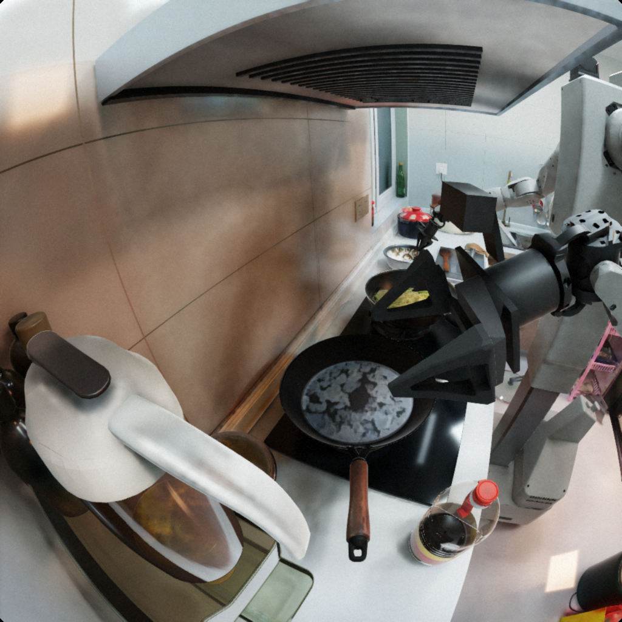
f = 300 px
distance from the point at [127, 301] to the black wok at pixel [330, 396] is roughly 0.46 meters
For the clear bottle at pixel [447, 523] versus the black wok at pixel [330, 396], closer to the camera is the clear bottle.
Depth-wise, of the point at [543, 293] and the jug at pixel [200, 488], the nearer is the jug at pixel [200, 488].
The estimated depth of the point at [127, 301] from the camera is 0.39 meters.
